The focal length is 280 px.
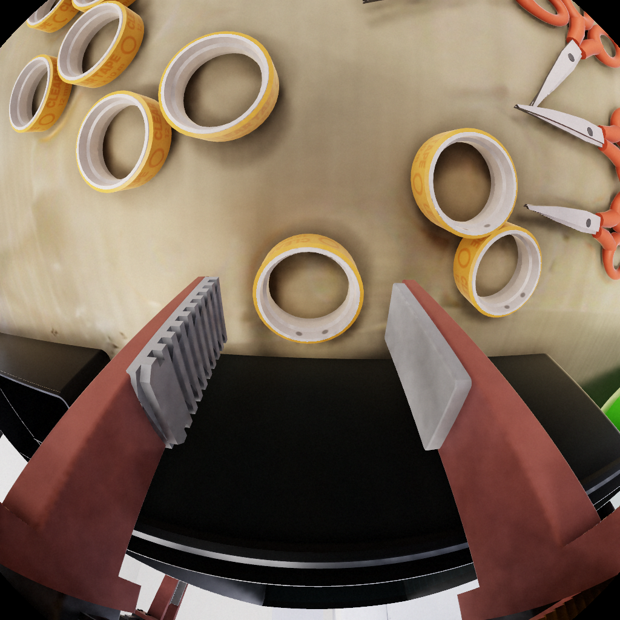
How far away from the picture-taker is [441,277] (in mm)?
95

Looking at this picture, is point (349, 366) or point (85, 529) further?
point (349, 366)

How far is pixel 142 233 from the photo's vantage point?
3.48 inches

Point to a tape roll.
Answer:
(269,312)

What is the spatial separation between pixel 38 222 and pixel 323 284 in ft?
0.452

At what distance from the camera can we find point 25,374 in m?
0.085

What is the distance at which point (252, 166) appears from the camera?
7.9 cm

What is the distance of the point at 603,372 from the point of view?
0.123 meters

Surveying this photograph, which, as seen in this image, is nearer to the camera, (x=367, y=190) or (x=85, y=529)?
(x=85, y=529)

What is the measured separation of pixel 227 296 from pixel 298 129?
0.208ft

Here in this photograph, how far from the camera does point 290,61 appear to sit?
0.203ft

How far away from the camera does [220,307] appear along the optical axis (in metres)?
0.074

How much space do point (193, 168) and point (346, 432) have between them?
96mm

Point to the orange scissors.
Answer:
(563,119)

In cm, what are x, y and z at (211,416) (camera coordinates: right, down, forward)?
(-3.1, 3.3, 7.9)

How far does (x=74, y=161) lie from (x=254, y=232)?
8.5cm

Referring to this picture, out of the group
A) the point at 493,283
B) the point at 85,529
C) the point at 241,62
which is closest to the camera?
the point at 85,529

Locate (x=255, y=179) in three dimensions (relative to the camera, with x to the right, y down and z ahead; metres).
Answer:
(-0.017, -0.041, 0.081)

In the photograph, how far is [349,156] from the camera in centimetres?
7.7
